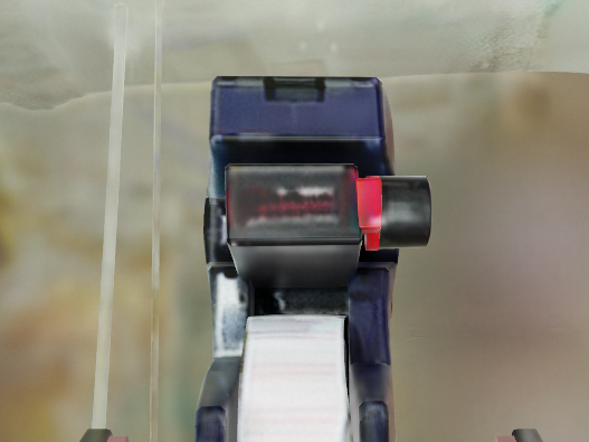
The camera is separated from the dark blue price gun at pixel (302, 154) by 23.1 centimeters.
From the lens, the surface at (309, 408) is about 18.5 centimeters away.
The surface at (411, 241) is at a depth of 19.9 centimeters.
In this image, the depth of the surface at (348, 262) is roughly 21.2 centimeters.
